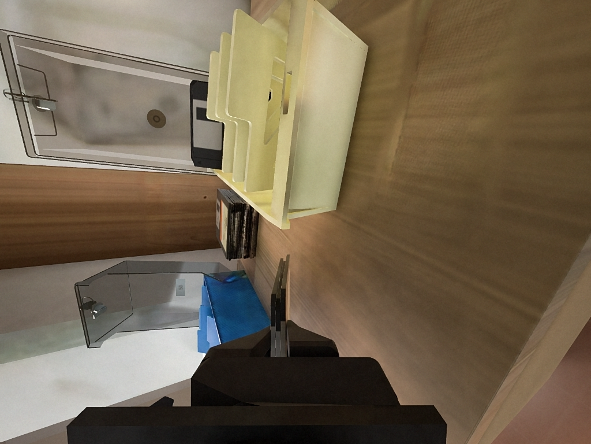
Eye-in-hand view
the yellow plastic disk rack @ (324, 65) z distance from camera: 13 cm
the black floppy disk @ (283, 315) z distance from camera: 14 cm
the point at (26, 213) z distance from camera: 54 cm
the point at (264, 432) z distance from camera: 6 cm
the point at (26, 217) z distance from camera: 54 cm
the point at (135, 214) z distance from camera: 64 cm
